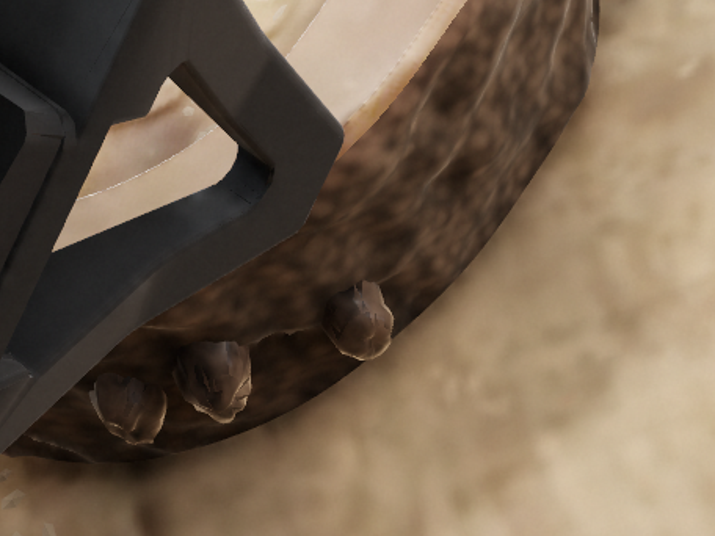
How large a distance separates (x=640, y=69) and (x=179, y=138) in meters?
0.075

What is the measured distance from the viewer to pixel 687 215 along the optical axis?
17.83 inches

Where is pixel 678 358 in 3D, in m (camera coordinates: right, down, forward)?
(0.047, 0.013, 0.443)

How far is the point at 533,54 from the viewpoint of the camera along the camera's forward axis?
448 mm

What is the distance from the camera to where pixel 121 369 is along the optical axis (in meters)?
0.434

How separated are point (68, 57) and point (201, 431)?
6.97 inches

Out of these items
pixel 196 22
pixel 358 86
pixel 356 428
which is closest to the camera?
pixel 196 22

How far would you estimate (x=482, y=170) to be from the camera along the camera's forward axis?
1.466ft

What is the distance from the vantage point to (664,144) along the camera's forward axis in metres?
0.460

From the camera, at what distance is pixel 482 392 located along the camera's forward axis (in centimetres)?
45.1

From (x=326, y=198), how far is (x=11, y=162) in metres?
0.144

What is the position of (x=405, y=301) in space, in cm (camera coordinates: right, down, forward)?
(0.7, 0.5, 45.4)

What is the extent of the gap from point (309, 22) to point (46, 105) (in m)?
0.166

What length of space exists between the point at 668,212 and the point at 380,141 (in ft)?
0.184

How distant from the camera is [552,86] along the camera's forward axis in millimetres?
457

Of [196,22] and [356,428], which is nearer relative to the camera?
[196,22]

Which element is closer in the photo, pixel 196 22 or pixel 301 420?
pixel 196 22

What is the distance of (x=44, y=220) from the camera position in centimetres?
28.6

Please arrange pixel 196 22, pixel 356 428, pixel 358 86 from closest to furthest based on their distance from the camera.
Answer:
pixel 196 22, pixel 358 86, pixel 356 428

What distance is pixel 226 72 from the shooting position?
1.029ft

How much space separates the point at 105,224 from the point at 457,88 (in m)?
0.054

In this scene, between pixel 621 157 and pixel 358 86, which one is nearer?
pixel 358 86

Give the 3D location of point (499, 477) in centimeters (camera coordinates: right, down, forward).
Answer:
(2.1, 3.1, 44.4)
